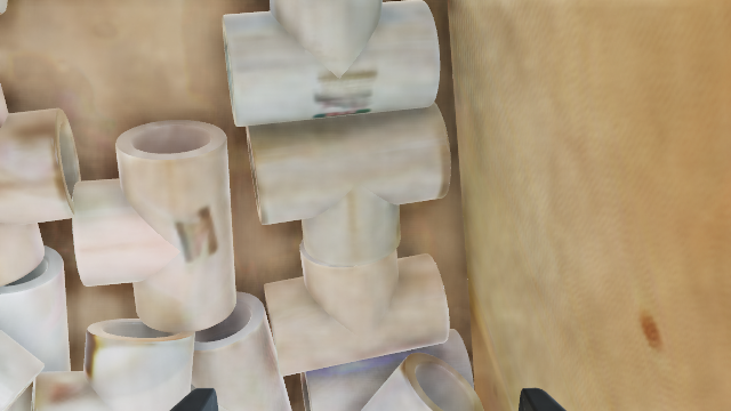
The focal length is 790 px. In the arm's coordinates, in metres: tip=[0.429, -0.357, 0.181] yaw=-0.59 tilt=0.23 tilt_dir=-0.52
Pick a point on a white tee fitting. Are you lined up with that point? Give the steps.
White tee fitting: at (335, 64)
Where the gripper would land: (266, 110)
Error right in the picture ≈ 0.020 m
Error up in the picture ≈ 0.013 m
Picture right, in the arm's axes = (cos(yaw), sin(yaw)) = (cos(-0.59), sin(-0.59)) = (0.831, -0.556)
Picture up, in the arm's axes = (-sin(yaw), cos(yaw)) = (0.556, 0.831)
Move = error right × picture right + error up × picture up = 0.020 × (0.831, -0.556) + 0.013 × (0.556, 0.831) = (0.024, 0.000) m
Goal = tip + move = (0.429, -0.357) + (0.024, 0.000) = (0.453, -0.357) m
Length of the move = √(0.024² + 0.000²) = 0.024 m
Lined up (within 0.02 m)? 0.024 ≥ 0.02, so no
